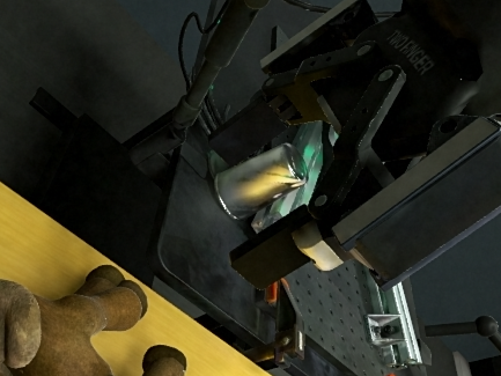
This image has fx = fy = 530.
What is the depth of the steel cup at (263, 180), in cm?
58.6
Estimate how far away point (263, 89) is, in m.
0.268
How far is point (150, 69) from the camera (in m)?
2.011
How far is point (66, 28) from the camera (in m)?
1.713
